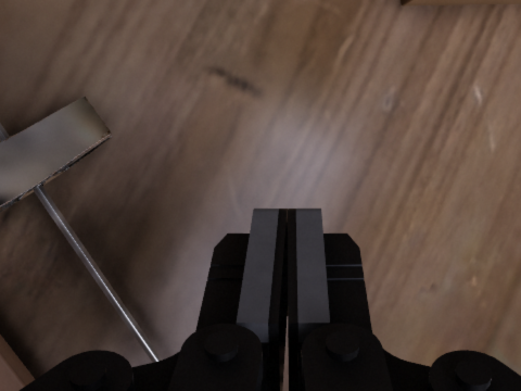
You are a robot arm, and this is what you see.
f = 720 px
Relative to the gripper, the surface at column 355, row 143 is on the right.
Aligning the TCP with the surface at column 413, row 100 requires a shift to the right.
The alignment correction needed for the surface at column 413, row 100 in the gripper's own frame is 41 mm right and 15 mm down.
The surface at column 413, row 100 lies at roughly 252 mm from the camera.
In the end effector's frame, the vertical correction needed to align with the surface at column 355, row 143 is 25 mm down.
